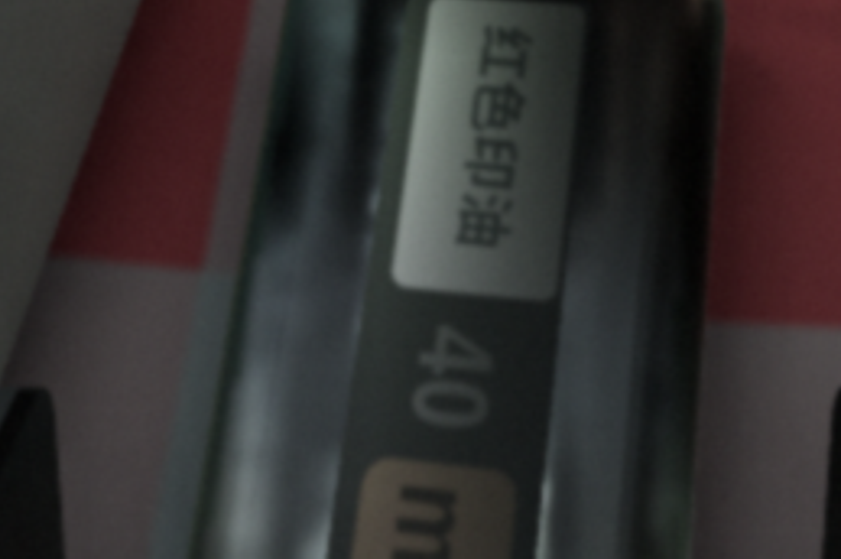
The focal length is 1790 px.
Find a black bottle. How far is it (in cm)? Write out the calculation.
Pixel: (391, 238)
Opposite edges: (244, 234), (710, 266)
Apparent span = sqrt((710 - 244)^2 + (266 - 234)^2) = 467 px
True span: about 4.4 cm
Distance from the camera = focal length * true span / apparent span = 1790 * 4.4 / 467 = 16.9 cm
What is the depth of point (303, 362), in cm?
16.2
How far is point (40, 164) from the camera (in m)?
0.19
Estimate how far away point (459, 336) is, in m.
0.16
